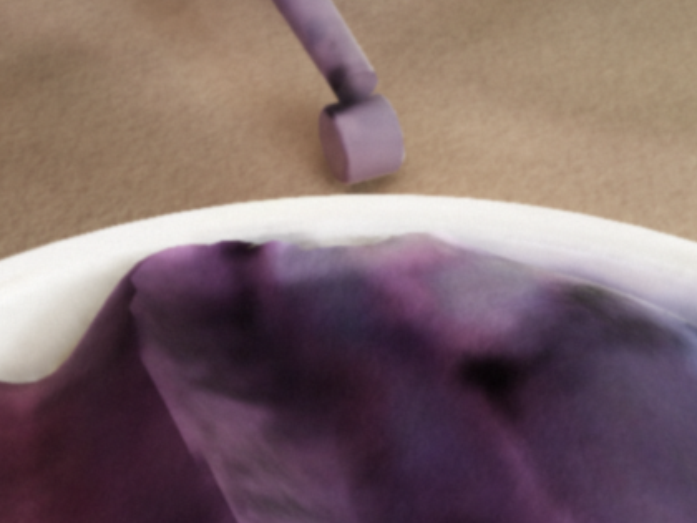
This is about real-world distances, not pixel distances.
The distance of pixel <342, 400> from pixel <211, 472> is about 5.8 centimetres.
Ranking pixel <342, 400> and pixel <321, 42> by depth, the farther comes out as pixel <321, 42>.
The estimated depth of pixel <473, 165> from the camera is 98.7 centimetres.
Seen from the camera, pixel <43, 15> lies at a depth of 117.4 centimetres.
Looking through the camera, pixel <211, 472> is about 29.6 centimetres away.
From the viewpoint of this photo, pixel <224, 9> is 117.5 centimetres away.
